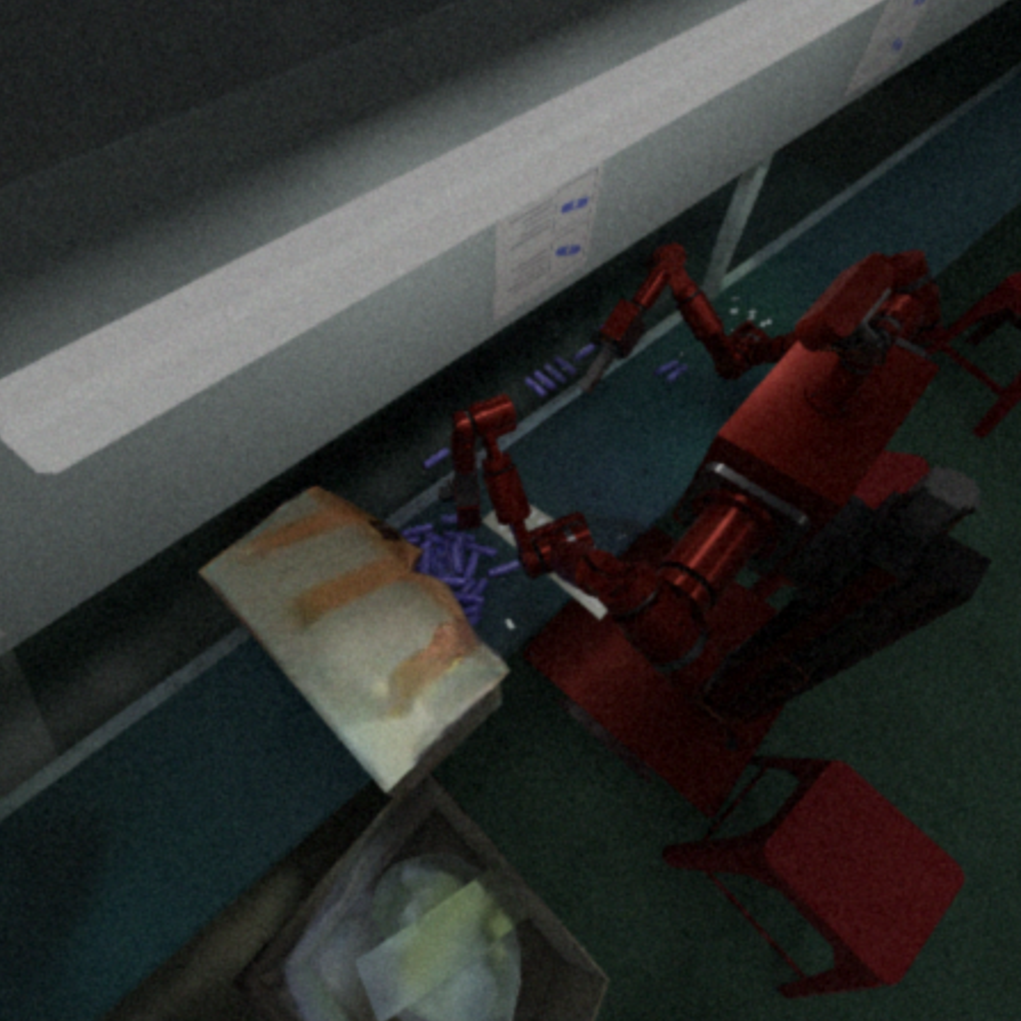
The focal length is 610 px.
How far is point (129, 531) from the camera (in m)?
0.745
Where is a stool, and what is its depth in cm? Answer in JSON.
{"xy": [905, 887], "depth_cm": 115.4}
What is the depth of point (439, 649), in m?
0.966
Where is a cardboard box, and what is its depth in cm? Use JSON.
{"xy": [304, 574], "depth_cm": 104.9}
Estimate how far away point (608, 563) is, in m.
0.836
